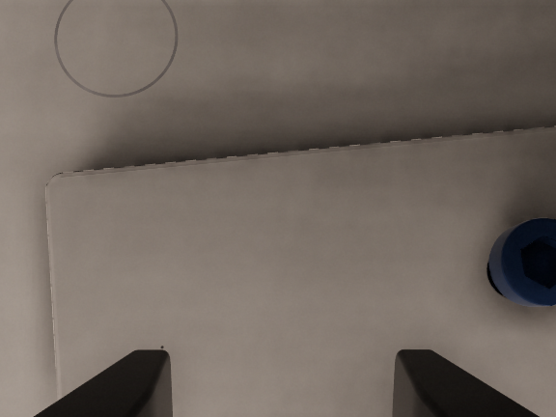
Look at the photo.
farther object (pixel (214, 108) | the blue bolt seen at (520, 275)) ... pixel (214, 108)
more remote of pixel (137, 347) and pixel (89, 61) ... pixel (89, 61)
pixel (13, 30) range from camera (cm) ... 15.9
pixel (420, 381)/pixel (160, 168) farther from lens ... pixel (160, 168)
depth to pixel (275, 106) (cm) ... 15.7
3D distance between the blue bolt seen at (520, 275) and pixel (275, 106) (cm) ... 5.6
